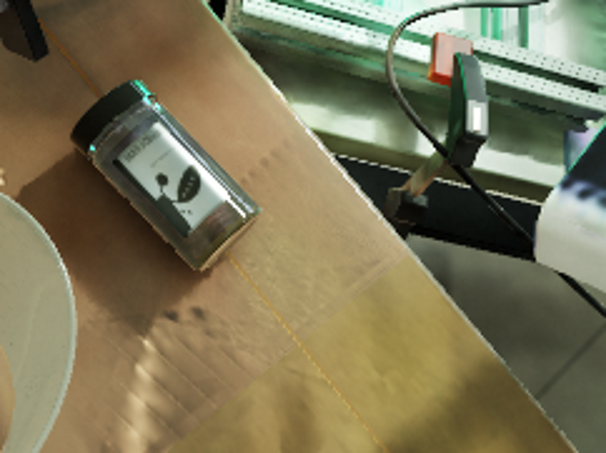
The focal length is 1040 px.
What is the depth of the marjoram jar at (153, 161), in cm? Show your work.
Actual size ≈ 9.5 cm
Edges: (97, 102), (234, 245)
Size in the image = √((234 − 97)² + (245 − 102)²) = 198 px
Depth = focal length × actual size / size in the image = 1040 × 9.5 / 198 = 49.9 cm
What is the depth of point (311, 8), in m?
0.712
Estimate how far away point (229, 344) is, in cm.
50.9
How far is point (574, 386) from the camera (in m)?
1.592
